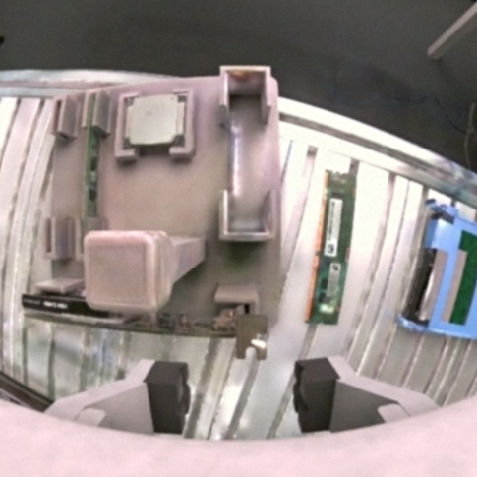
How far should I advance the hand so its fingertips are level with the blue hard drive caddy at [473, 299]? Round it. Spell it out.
thirteen centimetres
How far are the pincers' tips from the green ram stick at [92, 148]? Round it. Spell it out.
twenty-one centimetres
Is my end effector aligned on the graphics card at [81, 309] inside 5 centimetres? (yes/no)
no
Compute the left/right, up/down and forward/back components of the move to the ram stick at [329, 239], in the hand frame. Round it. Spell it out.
eight centimetres to the right, four centimetres up and fifteen centimetres forward
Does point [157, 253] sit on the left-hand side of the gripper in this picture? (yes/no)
yes
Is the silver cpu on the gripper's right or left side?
left
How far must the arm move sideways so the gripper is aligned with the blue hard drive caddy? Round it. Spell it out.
twenty-three centimetres to the right
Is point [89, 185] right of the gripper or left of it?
left
